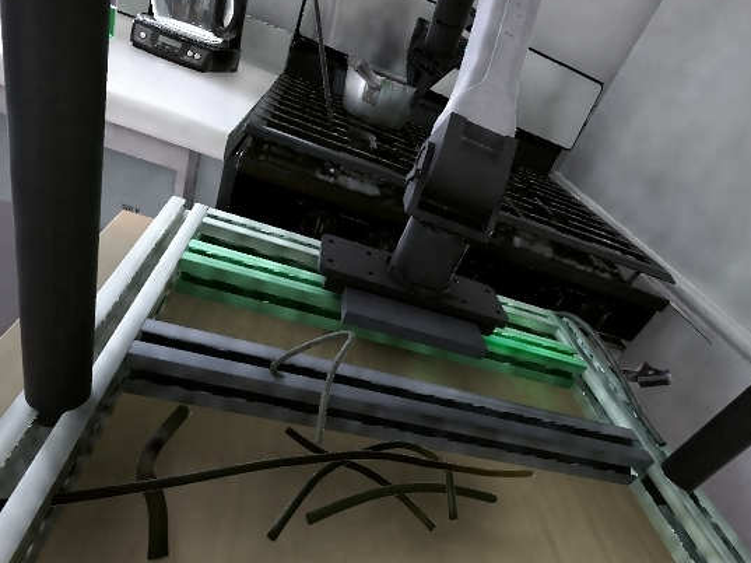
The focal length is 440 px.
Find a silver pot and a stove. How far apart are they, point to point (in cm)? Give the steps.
Silver pot: pixel (388, 101), depth ~ 81.0 cm
Stove: pixel (402, 147), depth ~ 82.6 cm
Offset in the image plane ~ 8.3 cm
Depth offset = 82.6 - 81.0 = 1.6 cm
Straight-line distance = sqrt(offset in the image plane**2 + depth offset**2) = sqrt(8.3**2 + 1.6**2) = 8.5 cm
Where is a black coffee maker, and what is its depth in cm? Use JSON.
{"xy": [185, 55], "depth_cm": 83.2}
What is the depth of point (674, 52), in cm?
102.7
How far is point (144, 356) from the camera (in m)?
0.282
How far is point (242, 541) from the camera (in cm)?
25.0
